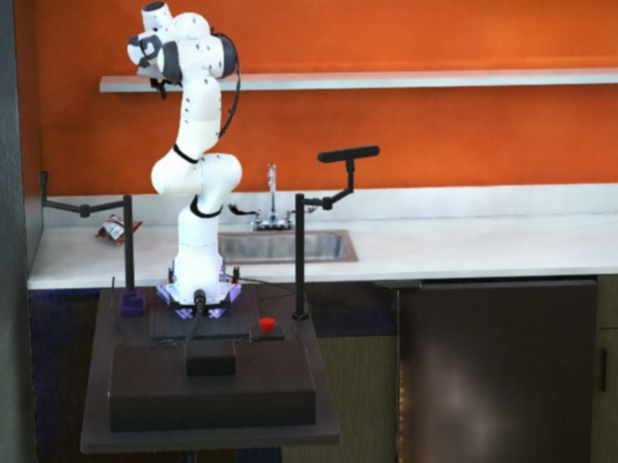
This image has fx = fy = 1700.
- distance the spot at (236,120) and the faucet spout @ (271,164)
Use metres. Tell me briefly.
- I'd say 0.23m.
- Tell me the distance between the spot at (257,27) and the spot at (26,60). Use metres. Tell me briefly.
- 0.78m or so.
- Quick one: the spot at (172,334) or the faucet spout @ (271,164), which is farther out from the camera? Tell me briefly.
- I think the faucet spout @ (271,164).
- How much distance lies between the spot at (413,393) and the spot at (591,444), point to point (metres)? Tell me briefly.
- They're about 0.61m apart.
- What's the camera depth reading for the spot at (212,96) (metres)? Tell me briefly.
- Looks like 4.59m.
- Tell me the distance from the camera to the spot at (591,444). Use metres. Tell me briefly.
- Looks like 5.33m.
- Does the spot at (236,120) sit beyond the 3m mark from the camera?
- Yes.
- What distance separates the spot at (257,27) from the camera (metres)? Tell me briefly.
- 5.52m or so.
